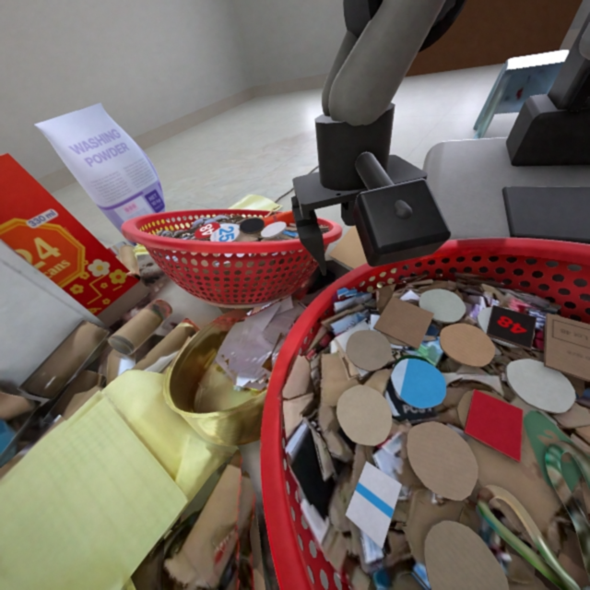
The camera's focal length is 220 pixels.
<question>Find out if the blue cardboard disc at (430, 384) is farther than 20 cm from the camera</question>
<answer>Yes.</answer>
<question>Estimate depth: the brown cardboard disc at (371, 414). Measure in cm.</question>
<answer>24.4</answer>
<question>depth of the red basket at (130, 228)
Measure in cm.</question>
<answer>37.0</answer>
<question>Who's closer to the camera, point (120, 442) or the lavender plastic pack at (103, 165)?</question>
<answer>point (120, 442)</answer>
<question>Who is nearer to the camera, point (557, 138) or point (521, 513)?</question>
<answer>point (521, 513)</answer>
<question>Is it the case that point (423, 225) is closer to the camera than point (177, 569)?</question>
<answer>Yes.</answer>
